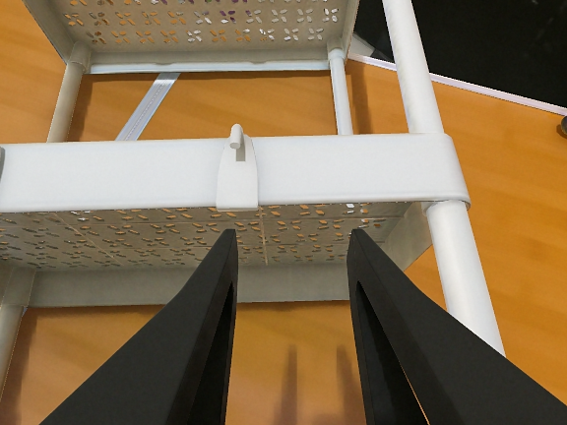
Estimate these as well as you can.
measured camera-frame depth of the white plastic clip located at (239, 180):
15.2cm
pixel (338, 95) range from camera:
39.4cm
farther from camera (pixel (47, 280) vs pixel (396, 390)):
pixel (47, 280)
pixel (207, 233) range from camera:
25.9cm
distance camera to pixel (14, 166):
15.8cm
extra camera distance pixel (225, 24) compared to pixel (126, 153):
24.8cm
